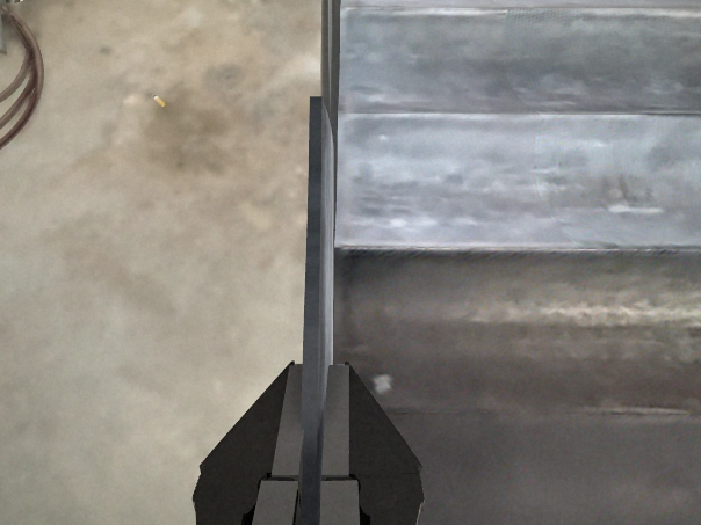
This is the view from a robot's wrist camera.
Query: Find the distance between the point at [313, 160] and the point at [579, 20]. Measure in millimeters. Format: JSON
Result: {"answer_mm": 165}
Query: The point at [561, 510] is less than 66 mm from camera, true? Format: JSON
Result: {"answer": false}
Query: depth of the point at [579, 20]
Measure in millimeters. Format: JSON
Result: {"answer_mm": 224}
